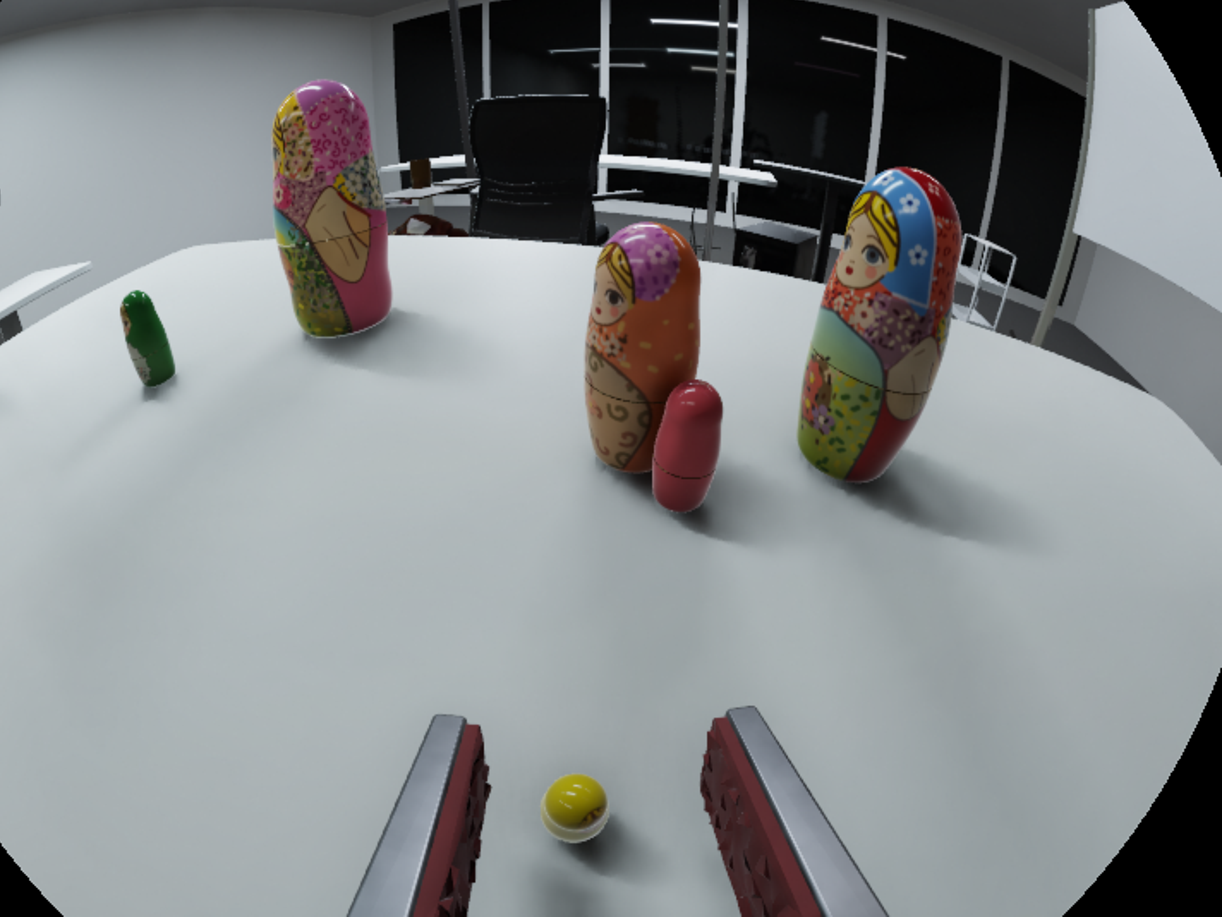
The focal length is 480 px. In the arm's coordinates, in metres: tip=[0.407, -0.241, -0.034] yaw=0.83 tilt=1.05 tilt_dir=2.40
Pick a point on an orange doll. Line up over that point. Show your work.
Orange doll: at (661, 306)
Spot straight below the gripper: (592, 780)
Error right in the picture ≈ 0.026 m
Error up in the picture ≈ 0.117 m
Picture right, in the arm's axes = (cos(yaw), sin(yaw)) = (cos(0.83), sin(0.83)) = (0.675, 0.738)
Picture up, in the arm's axes = (-sin(yaw), cos(yaw)) = (-0.738, 0.675)
Move = error right * picture right + error up * picture up = 0.026 * (0.675, 0.738) + 0.117 * (-0.738, 0.675) = (-0.069, 0.098) m
Target = tip + move = (0.407, -0.241) + (-0.069, 0.098) = (0.338, -0.143) m
Length of the move = sqrt((-0.069)^2 + 0.098^2) = 0.120 m
Lined up before the move (within 0.02 m)? 0.120 >= 0.02, so no
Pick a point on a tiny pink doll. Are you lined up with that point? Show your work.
Tiny pink doll: at (666, 495)
Spot straight below the gripper: (592, 780)
Error right in the picture ≈ 0.031 m
Error up in the picture ≈ 0.098 m
Picture right, in the arm's axes = (cos(yaw), sin(yaw)) = (cos(0.83), sin(0.83)) = (0.675, 0.738)
Picture up, in the arm's axes = (-sin(yaw), cos(yaw)) = (-0.738, 0.675)
Move = error right * picture right + error up * picture up = 0.031 * (0.675, 0.738) + 0.098 * (-0.738, 0.675) = (-0.051, 0.089) m
Target = tip + move = (0.407, -0.241) + (-0.051, 0.089) = (0.356, -0.152) m
Length of the move = sqrt((-0.051)^2 + 0.089^2) = 0.103 m
Lined up (within 0.02 m)? 0.103 >= 0.02, so no
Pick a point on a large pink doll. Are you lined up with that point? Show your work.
Large pink doll: at (349, 279)
Spot straight below the gripper: (592, 780)
Error right in the picture ≈ -0.141 m
Error up in the picture ≈ 0.259 m
Picture right, in the arm's axes = (cos(yaw), sin(yaw)) = (cos(0.83), sin(0.83)) = (0.675, 0.738)
Picture up, in the arm's axes = (-sin(yaw), cos(yaw)) = (-0.738, 0.675)
Move = error right * picture right + error up * picture up = -0.141 * (0.675, 0.738) + 0.259 * (-0.738, 0.675) = (-0.286, 0.071) m
Target = tip + move = (0.407, -0.241) + (-0.286, 0.071) = (0.121, -0.170) m
Length of the move = sqrt((-0.286)^2 + 0.071^2) = 0.295 m
Lined up (within 0.02 m)? 0.295 >= 0.02, so no
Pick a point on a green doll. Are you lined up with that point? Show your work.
Green doll: at (138, 320)
Spot straight below the gripper: (592, 780)
Error right in the picture ≈ -0.280 m
Error up in the picture ≈ 0.199 m
Picture right, in the arm's axes = (cos(yaw), sin(yaw)) = (cos(0.83), sin(0.83)) = (0.675, 0.738)
Picture up, in the arm's axes = (-sin(yaw), cos(yaw)) = (-0.738, 0.675)
Move = error right * picture right + error up * picture up = -0.280 * (0.675, 0.738) + 0.199 * (-0.738, 0.675) = (-0.336, -0.072) m
Target = tip + move = (0.407, -0.241) + (-0.336, -0.072) = (0.071, -0.313) m
Length of the move = sqrt((-0.336)^2 + (-0.072)^2) = 0.344 m
Lined up (within 0.02 m)? 0.344 >= 0.02, so no
